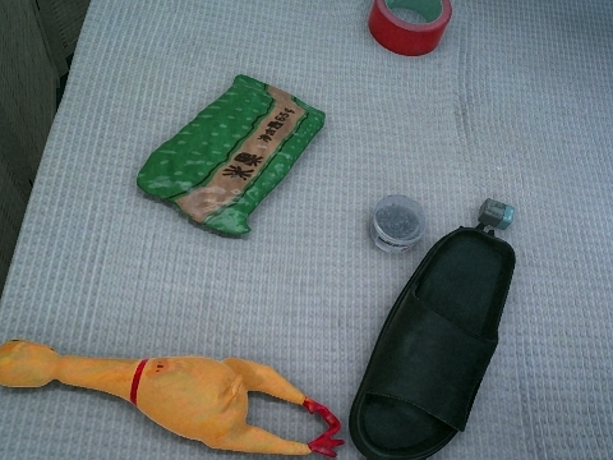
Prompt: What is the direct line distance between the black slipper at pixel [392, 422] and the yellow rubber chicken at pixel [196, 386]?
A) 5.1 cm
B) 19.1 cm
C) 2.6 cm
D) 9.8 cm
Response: B)

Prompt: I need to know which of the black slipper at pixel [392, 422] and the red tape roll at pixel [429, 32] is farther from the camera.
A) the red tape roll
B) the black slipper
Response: A)

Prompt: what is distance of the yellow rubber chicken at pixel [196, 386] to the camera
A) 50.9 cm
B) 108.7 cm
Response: A)

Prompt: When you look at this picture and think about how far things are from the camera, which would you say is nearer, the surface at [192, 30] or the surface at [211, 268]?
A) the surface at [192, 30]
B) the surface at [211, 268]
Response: B)

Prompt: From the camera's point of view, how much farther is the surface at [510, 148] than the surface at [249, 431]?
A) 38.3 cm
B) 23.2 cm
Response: B)

